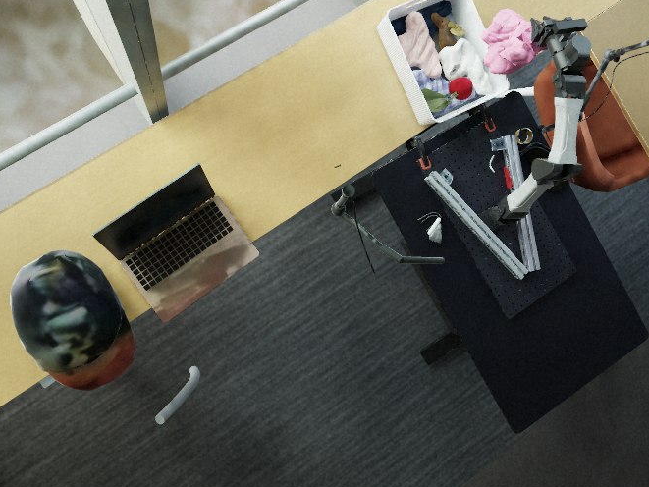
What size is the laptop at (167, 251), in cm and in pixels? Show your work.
Real size ≈ 33.5 cm
Opposite edges: (130, 277), (229, 211)
Apparent size = √((229 − 130)² + (277 − 211)²) = 119 px
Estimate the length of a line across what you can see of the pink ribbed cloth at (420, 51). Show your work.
Real size ≈ 20.6 cm
Opposite edges: (406, 18), (431, 77)
Apparent size = √((431 − 406)² + (77 − 18)²) = 64 px
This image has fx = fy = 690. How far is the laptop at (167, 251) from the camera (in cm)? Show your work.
Depth = focal length × real size / apparent size = 690 × 33.5 / 119 = 194.2 cm
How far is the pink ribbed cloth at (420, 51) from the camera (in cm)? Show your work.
Depth = focal length × real size / apparent size = 690 × 20.6 / 64 = 222.1 cm
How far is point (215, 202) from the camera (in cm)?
206.7
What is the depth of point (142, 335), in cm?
269.0
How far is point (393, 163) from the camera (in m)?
2.233
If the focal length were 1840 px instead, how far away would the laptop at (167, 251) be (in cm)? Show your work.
Depth = focal length × real size / apparent size = 1840 × 33.5 / 119 = 518.0 cm
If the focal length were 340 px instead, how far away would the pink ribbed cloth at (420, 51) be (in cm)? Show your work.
Depth = focal length × real size / apparent size = 340 × 20.6 / 64 = 109.4 cm
